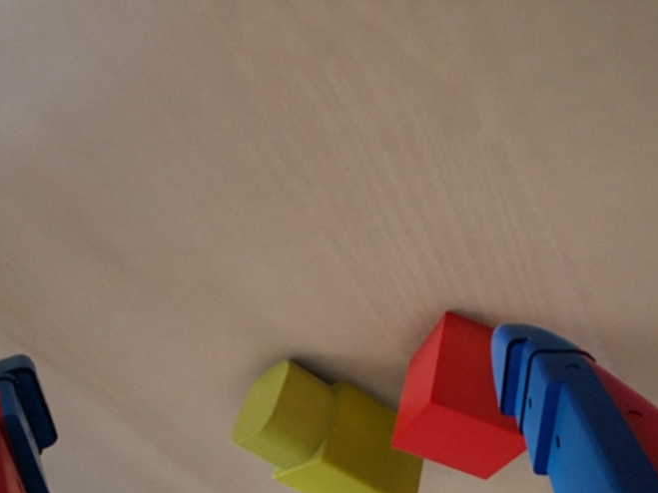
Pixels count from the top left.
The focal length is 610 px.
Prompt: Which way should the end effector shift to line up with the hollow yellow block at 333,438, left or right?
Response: Left

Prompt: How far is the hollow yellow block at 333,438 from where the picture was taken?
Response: About 196 millimetres

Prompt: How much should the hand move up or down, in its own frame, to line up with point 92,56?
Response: 31 millimetres up

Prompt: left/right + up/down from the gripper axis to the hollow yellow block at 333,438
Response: 18 millimetres left, 87 millimetres down

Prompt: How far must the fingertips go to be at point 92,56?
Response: About 99 millimetres

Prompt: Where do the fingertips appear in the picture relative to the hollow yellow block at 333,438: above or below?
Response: Above

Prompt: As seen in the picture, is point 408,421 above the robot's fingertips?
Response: No

